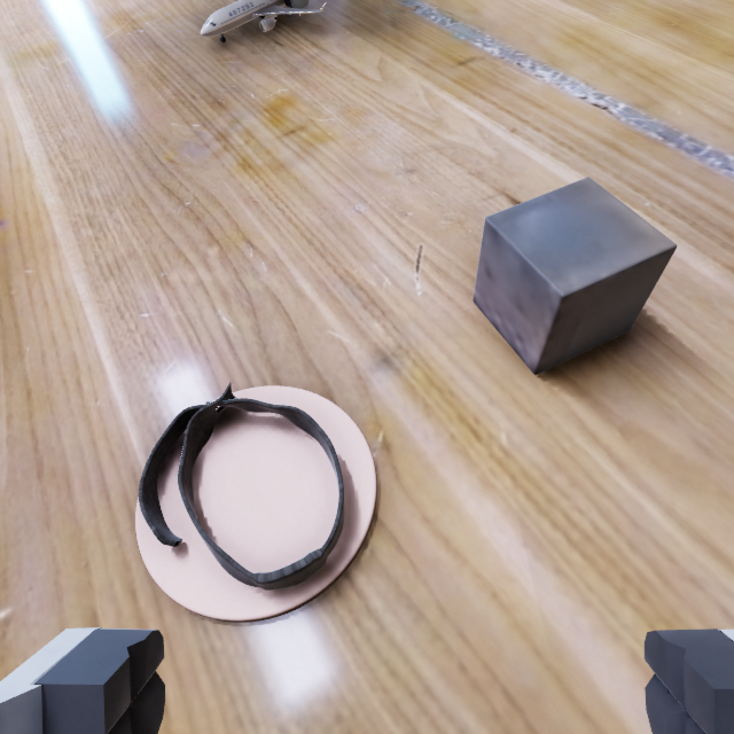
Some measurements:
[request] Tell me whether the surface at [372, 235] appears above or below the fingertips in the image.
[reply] The surface at [372, 235] appears above the fingertips in the image.
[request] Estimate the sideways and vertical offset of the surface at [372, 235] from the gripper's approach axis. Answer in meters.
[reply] To line the gripper up with the surface at [372, 235] in its own frame, it should move 0.012 m to the left and 0.125 m up.
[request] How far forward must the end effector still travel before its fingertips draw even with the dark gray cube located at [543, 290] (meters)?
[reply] I'd say 0.116 m.
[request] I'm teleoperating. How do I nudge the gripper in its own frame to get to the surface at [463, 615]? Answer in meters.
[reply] The fingertips will meet the surface at [463, 615] after a gripper-frame move of 0.024 m to the right, 0.038 m down and 0.094 m forward.
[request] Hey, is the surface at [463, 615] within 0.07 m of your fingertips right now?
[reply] No
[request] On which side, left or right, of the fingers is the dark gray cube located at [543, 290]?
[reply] Right!
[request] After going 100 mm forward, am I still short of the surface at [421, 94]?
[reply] Yes
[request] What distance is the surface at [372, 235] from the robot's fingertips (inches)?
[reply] The fingertips are 9.6 in from the surface at [372, 235].
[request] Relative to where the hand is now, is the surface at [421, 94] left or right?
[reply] Confirmed: right.
